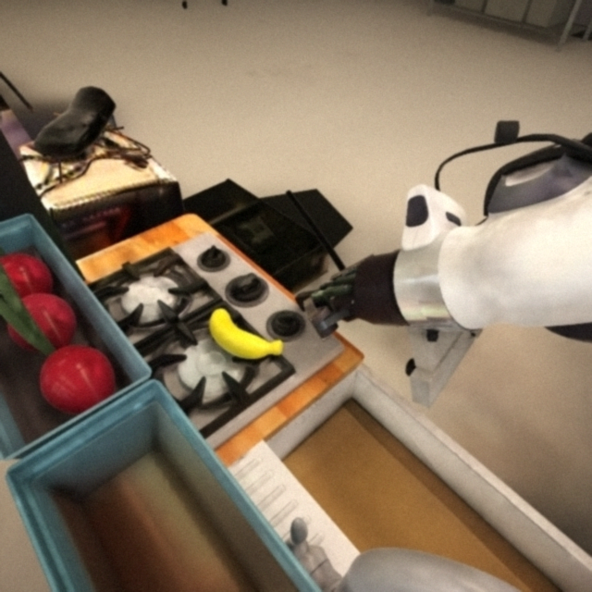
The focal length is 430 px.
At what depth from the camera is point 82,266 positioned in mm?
621

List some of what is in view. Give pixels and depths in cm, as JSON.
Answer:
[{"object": "stove knob", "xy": [216, 260], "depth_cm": 59.9}, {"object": "yellow banana", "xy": [226, 337], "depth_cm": 45.6}, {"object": "toy radish", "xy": [65, 376], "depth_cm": 30.5}]

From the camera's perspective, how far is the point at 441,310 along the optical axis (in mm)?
342

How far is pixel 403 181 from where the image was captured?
1866 mm

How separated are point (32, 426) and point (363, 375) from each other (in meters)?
0.342

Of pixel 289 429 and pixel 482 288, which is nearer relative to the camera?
pixel 482 288

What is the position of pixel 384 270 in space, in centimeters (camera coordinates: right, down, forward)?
(8.1, -2.3, 39.0)

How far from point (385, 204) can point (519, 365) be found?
826 millimetres

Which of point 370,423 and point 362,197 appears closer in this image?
point 370,423

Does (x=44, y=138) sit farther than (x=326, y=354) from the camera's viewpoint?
Yes

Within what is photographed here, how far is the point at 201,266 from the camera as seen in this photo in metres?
0.601

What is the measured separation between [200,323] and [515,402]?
948mm

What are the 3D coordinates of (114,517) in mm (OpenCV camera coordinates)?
(-126, 153, 295)

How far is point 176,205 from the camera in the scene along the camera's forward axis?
0.886m

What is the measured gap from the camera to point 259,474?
0.419m

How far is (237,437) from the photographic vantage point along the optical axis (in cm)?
44.5

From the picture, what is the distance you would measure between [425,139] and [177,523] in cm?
220.5

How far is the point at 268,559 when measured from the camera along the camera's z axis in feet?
0.787
